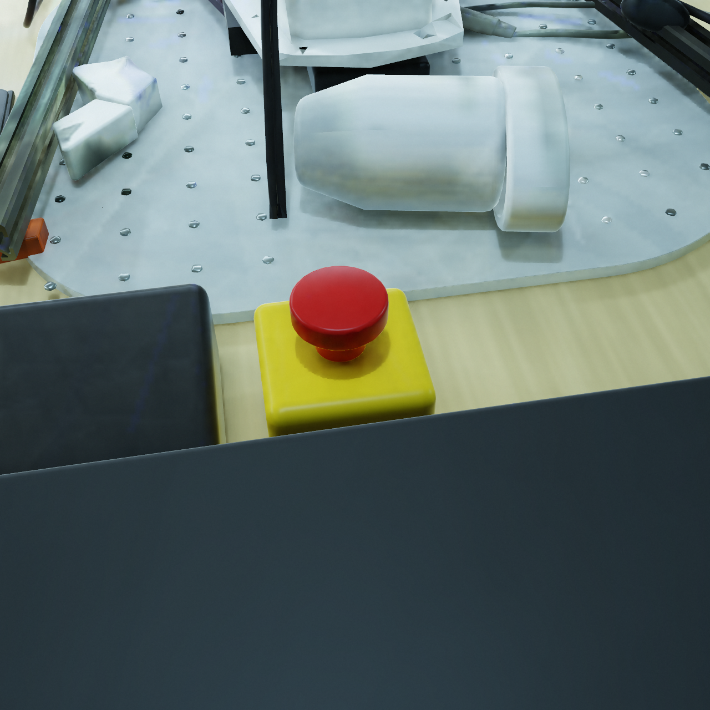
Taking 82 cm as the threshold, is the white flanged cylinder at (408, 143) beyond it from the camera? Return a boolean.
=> false
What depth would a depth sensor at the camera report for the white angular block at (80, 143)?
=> 51.5 cm
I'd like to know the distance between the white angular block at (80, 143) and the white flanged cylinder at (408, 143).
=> 20.3 cm
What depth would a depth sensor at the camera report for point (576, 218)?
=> 50.2 cm
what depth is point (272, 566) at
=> 25.8 cm
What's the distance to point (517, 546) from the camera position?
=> 26.2 cm
